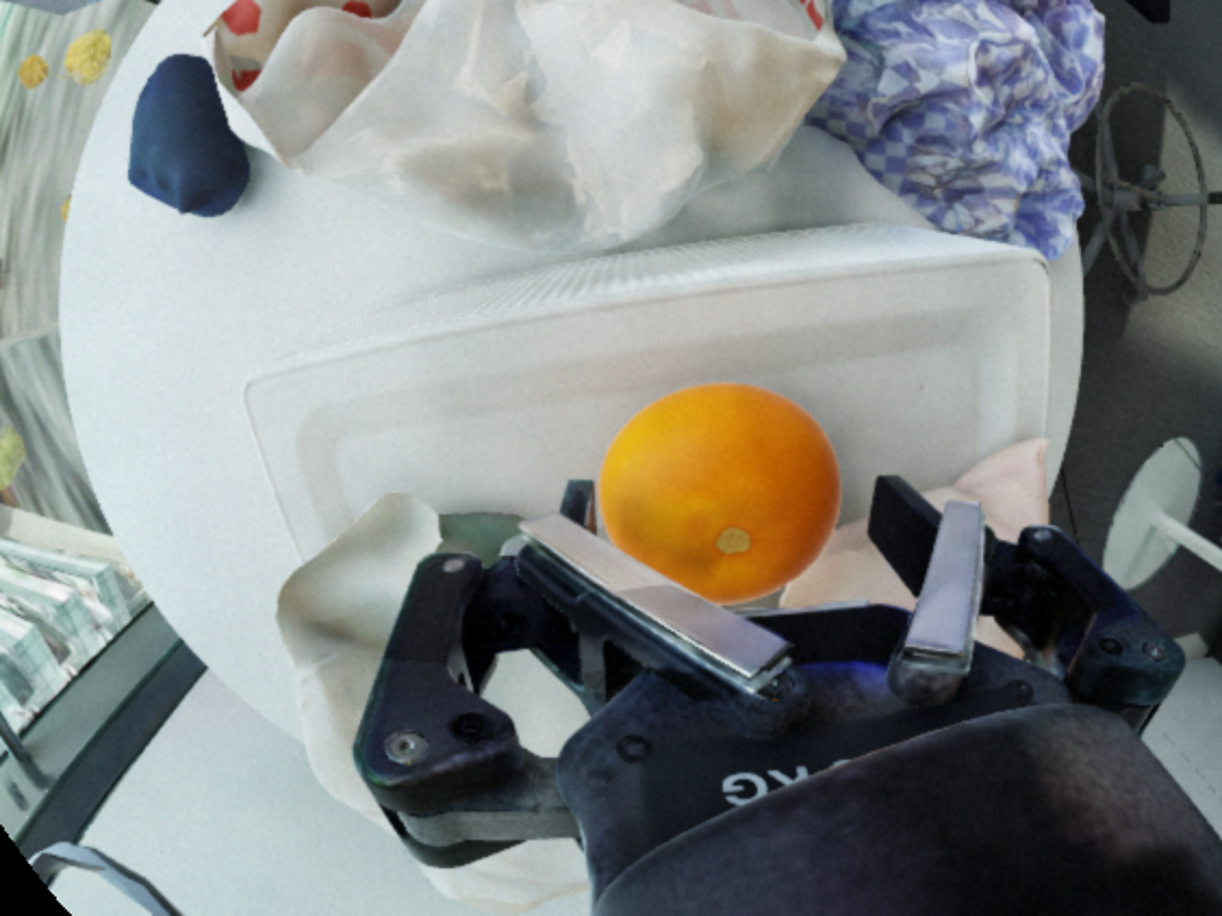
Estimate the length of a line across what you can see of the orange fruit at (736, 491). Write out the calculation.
True size ≈ 7.4 cm
Edge pixels: (621, 428), (826, 542)
Size in pixels = √((826 − 621)² + (542 − 428)²) = 235 px
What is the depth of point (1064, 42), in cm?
24.0
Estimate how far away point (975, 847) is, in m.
0.024
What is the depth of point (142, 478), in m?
0.358
